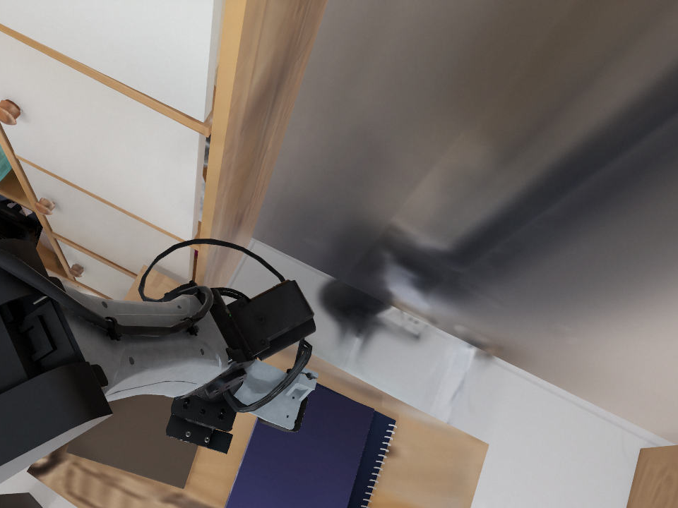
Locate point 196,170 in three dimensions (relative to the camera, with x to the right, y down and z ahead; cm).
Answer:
(-12.9, -7.5, 53.9)

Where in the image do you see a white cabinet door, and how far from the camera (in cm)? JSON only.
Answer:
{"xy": [144, 178], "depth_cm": 59.9}

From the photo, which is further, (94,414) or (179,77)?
(179,77)

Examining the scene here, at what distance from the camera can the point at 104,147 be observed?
57.4cm

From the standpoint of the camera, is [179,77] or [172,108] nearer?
[179,77]

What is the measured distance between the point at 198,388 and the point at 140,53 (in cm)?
24.6

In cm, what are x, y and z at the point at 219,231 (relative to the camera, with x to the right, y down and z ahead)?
(-14.5, -2.7, 72.2)

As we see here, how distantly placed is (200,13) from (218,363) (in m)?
0.230

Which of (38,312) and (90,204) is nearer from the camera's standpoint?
(38,312)

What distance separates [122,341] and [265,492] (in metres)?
0.480

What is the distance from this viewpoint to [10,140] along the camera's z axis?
0.654 metres

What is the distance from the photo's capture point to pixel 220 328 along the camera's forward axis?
46.2 centimetres

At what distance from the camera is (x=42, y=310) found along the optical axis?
27.2cm

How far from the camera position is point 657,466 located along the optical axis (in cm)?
129.3

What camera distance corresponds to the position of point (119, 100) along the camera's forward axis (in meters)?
0.487

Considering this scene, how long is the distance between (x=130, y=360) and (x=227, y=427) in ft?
1.050

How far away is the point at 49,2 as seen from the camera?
406mm

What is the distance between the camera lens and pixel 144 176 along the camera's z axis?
59.5 centimetres
